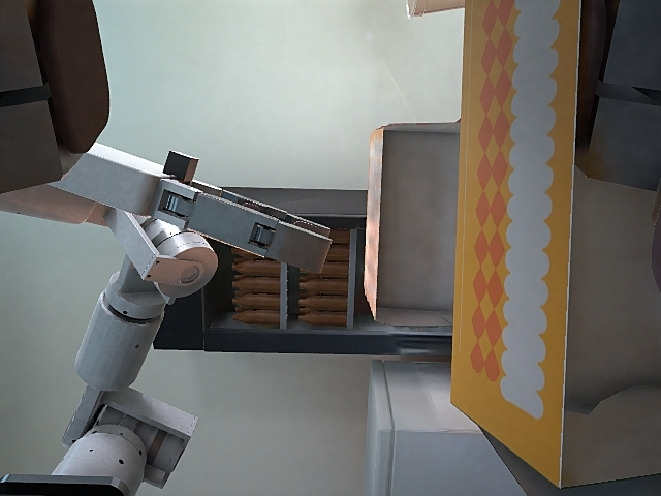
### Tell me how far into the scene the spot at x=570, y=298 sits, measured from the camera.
Roughly 16.7 centimetres.

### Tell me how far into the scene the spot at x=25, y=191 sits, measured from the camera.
Roughly 72.2 centimetres.

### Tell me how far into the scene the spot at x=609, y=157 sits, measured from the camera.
Roughly 11.6 centimetres.

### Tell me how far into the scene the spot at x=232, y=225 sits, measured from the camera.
Roughly 57.5 centimetres.

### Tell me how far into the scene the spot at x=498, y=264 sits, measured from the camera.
Roughly 14.0 centimetres.

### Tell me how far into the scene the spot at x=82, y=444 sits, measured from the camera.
Roughly 88.5 centimetres.

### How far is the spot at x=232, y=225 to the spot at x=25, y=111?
Roughly 46.6 centimetres.

